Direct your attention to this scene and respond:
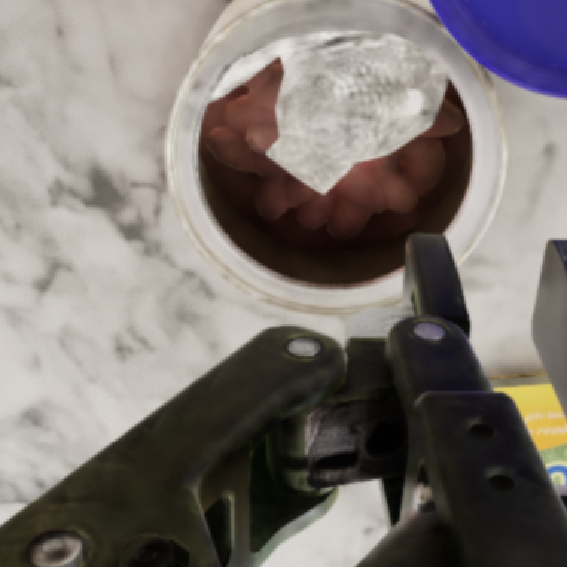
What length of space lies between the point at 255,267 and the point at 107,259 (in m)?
0.09

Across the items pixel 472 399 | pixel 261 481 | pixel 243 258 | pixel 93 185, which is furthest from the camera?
pixel 93 185

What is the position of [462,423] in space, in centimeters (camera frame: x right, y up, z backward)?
(2.0, -1.6, -9.6)

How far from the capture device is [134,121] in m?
0.28

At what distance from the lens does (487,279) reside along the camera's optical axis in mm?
295

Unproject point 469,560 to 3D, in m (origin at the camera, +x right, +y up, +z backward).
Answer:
(0.017, -0.026, -0.078)

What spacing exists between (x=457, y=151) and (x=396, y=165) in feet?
0.06

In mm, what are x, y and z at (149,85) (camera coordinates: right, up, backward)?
(-41, 61, -270)

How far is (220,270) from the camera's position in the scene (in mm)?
230

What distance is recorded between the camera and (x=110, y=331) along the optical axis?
12.26 inches

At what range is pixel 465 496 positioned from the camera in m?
0.09

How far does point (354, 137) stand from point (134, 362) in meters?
0.14

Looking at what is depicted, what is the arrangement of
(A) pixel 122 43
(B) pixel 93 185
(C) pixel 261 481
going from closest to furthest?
(C) pixel 261 481, (A) pixel 122 43, (B) pixel 93 185

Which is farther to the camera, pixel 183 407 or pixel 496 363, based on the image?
pixel 496 363

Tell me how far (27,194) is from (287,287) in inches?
4.18

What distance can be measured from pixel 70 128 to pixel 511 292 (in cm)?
15.6

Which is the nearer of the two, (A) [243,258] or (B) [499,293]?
(A) [243,258]

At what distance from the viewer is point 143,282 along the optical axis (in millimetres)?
302

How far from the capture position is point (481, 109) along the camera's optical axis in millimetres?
210

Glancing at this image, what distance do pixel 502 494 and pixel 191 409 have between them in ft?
0.13

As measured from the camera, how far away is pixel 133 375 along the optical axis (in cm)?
32.0

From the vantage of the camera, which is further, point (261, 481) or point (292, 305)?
point (292, 305)

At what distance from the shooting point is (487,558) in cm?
7.7
